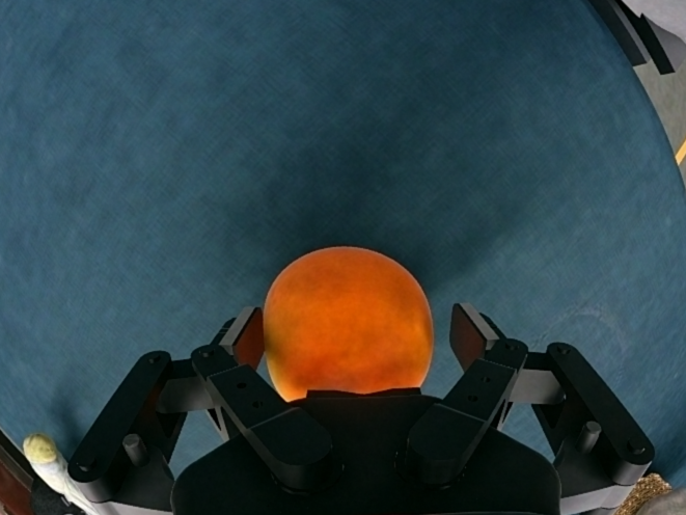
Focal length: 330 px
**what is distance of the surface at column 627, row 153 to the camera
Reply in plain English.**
The distance between the lens and the surface at column 627, row 153 is 15.9 cm.

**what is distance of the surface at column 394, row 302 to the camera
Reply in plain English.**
The distance between the lens and the surface at column 394, row 302 is 11.5 cm.

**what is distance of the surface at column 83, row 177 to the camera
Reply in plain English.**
The distance between the lens and the surface at column 83, row 177 is 15.9 cm.

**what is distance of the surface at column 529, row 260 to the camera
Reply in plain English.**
The distance between the lens and the surface at column 529, row 260 is 17.6 cm.

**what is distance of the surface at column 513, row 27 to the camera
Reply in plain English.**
The distance between the lens and the surface at column 513, row 27 is 14.2 cm.

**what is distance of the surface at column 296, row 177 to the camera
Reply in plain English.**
The distance between the lens and the surface at column 296, row 177 is 16.4 cm.

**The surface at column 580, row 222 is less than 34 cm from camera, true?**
Yes.

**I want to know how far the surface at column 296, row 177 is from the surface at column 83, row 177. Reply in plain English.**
Going straight from the surface at column 296, row 177 to the surface at column 83, row 177 covers 13.8 cm.

